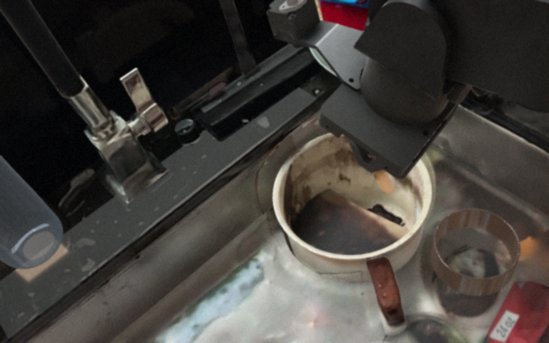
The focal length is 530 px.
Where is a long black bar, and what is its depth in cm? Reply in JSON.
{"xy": [228, 115], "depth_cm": 53.5}
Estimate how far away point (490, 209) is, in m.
0.55
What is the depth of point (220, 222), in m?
0.56
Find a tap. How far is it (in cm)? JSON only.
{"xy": [132, 160], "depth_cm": 49.6}
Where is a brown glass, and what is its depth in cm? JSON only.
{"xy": [444, 271], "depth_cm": 49.5}
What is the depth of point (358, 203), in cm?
64.6
